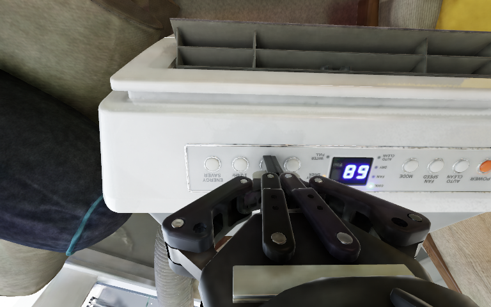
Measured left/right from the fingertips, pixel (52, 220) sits 9 in to the left.
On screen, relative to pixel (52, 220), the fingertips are higher.
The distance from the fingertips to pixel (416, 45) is 9 in.
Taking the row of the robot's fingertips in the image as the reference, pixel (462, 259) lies below it.
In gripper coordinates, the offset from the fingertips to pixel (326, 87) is 2 in to the right, 3 in up and 1 in forward.
